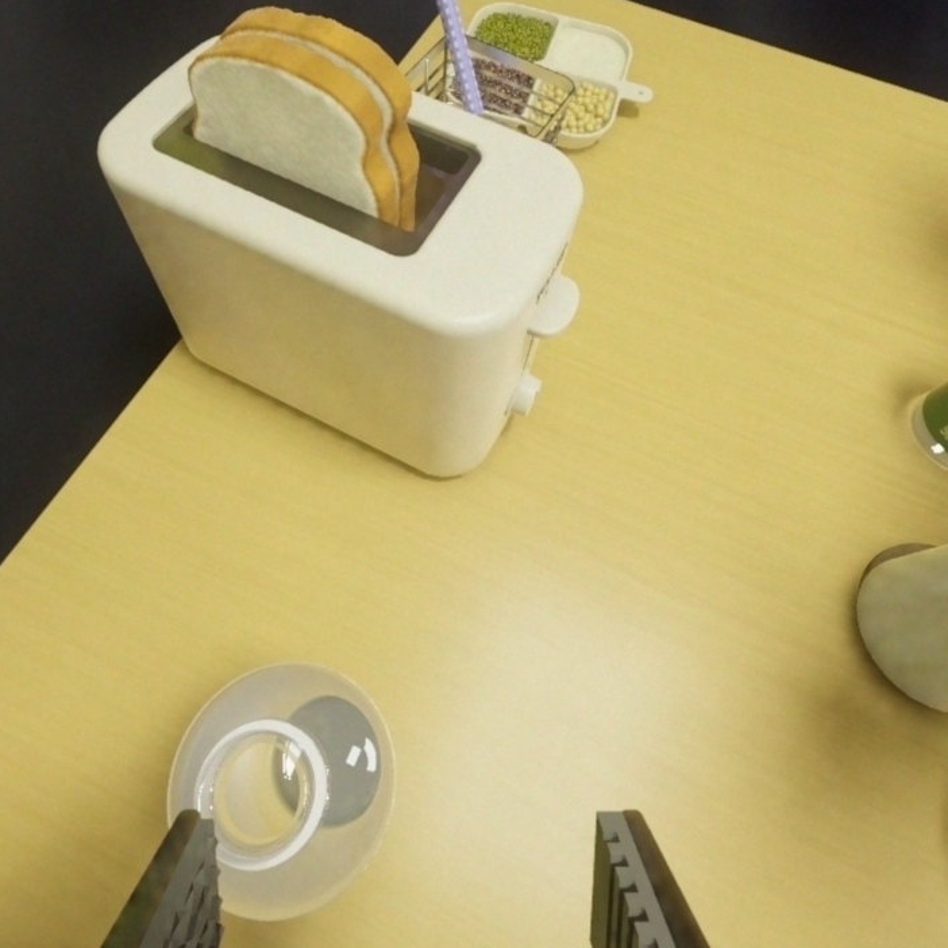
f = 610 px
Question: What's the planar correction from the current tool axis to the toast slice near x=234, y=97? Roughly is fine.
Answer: 8 centimetres left, 18 centimetres up

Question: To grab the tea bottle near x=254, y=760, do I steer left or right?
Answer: left

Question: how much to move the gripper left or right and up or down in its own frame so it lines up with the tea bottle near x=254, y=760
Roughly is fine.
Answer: 7 centimetres left, 10 centimetres down

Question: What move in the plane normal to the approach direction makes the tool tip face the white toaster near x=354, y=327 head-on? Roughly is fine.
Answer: 3 centimetres left, 9 centimetres up

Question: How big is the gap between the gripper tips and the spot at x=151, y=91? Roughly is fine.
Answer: 34 centimetres

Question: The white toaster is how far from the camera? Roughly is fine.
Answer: 28 centimetres

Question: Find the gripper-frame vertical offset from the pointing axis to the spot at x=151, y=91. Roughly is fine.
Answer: 20 centimetres up

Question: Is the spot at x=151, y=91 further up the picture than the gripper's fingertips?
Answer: yes

